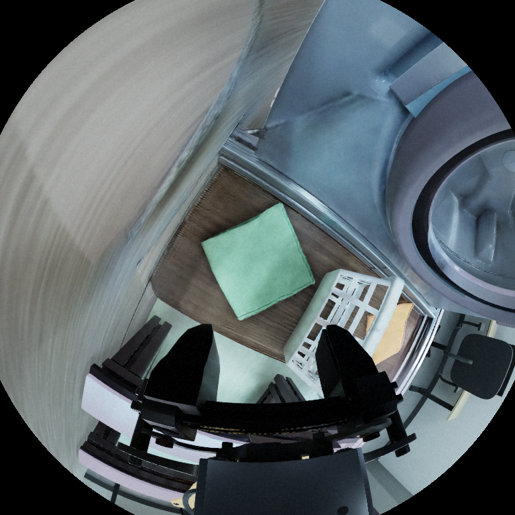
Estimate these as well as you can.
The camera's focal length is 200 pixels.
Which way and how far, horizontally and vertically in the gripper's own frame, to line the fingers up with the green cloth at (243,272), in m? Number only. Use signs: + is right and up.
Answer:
-0.020, -0.038
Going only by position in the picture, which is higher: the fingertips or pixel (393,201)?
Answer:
Pixel (393,201)
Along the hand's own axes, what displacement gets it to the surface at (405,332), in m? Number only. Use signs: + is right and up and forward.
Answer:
0.274, -0.180, 0.120
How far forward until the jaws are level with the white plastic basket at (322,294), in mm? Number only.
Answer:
91
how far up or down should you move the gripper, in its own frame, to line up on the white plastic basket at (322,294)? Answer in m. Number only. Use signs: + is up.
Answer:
-0.049
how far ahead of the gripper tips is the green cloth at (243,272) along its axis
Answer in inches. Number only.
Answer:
4.6
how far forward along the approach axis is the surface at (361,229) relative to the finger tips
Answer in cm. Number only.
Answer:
12.3
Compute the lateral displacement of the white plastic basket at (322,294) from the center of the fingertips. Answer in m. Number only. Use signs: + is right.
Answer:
0.062
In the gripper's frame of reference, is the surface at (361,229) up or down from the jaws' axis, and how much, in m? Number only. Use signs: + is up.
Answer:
0.013
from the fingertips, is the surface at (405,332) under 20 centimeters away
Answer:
No
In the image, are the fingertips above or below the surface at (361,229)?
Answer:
Below
